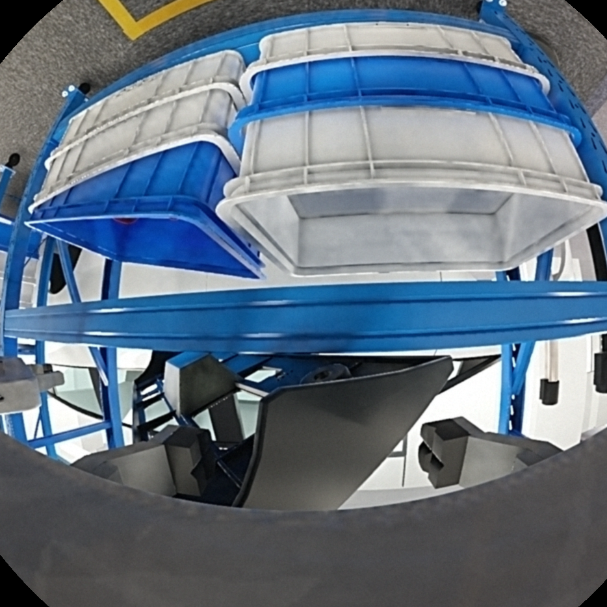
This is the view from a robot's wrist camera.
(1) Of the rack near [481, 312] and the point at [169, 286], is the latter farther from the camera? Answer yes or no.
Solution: yes
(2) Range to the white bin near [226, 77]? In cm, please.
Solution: roughly 32.4 centimeters
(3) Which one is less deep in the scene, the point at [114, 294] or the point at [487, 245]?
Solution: the point at [487, 245]
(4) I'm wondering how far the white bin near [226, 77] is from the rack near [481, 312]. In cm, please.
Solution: roughly 48.0 centimeters
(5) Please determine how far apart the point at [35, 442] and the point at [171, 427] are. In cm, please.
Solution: roughly 76.5 centimeters
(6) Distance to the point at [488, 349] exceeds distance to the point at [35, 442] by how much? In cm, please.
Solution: roughly 62.4 centimeters
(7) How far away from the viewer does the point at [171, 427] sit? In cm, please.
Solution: roughly 7.6 centimeters
